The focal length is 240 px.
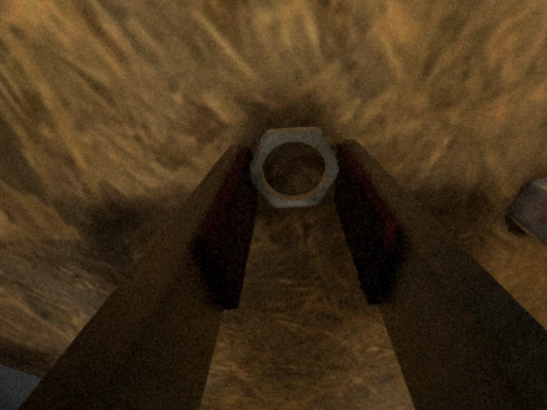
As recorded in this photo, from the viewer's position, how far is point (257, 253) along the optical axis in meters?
0.124

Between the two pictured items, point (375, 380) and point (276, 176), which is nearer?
point (276, 176)

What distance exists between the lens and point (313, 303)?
0.474 feet

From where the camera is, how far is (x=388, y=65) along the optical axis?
0.077 m

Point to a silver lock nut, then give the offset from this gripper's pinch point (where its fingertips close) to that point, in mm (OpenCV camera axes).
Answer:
(304, 133), offset (2, -10, -14)

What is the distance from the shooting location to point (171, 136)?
9.4cm

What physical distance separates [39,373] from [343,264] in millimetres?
248

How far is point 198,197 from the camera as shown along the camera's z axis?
0.048 metres

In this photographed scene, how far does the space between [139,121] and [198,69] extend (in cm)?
3.0

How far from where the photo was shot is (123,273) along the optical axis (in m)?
0.135

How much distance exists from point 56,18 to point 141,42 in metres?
0.024

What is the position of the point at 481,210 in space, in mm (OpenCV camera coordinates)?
(97, 3, 104)

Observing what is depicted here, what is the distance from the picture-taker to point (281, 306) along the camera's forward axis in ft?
0.482

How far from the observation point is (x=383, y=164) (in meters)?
0.095

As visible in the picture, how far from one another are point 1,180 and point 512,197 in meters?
0.220

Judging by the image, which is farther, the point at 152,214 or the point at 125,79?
the point at 152,214

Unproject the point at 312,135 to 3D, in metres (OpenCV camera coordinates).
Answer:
(0.011, -0.019, 0.066)

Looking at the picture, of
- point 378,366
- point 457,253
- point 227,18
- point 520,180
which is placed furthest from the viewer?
point 378,366
